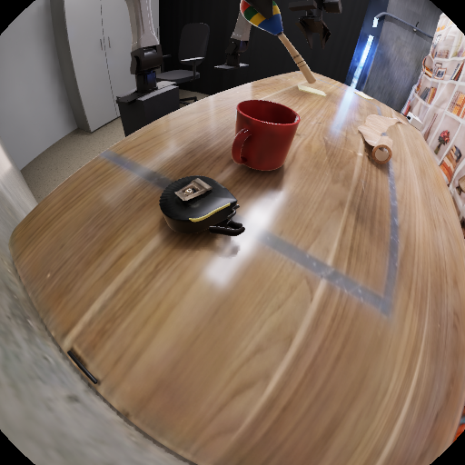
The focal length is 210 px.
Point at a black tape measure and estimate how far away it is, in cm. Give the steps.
Position in the image: (183, 205)
Edges: (159, 203), (239, 206)
Apparent size = √((239 − 159)² + (206 − 203)²) = 80 px
True size ≈ 8.3 cm
Depth = focal length × true size ÷ apparent size = 210 × 8.3 ÷ 80 = 21.8 cm
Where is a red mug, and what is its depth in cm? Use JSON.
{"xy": [269, 148], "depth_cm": 25.6}
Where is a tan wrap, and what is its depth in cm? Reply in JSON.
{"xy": [370, 130], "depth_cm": 47.1}
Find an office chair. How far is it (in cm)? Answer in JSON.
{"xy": [185, 61], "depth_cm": 155.2}
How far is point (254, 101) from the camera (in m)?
0.270
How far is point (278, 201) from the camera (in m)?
0.263
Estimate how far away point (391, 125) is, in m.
0.578
